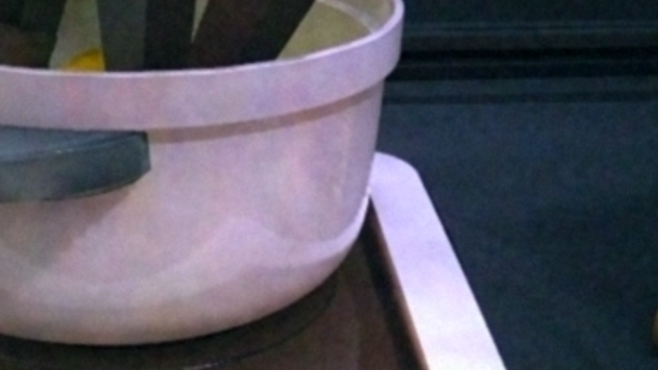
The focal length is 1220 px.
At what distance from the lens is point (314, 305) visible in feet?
0.804

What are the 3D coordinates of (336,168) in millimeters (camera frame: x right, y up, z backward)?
(1, 3, -225)

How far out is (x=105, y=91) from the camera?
0.190m

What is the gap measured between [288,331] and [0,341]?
0.179 feet

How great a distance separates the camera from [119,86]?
0.625 ft

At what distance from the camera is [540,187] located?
1.333 feet

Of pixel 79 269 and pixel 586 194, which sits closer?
pixel 79 269

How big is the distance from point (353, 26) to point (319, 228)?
0.190ft

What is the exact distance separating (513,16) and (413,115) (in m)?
0.185

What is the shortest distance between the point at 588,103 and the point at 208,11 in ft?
0.960

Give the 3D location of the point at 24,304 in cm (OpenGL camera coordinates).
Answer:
(-5.3, -2.1, -20.9)

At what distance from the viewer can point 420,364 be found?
226 mm

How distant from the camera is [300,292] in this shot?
0.232m

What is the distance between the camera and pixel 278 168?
0.694ft

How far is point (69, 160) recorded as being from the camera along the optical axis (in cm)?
18.7

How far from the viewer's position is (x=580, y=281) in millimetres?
341

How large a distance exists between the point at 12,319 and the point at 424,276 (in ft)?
0.297

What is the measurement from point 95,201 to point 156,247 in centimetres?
1.4

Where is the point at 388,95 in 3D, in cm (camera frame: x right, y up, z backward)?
(2.4, 3.6, -49.5)
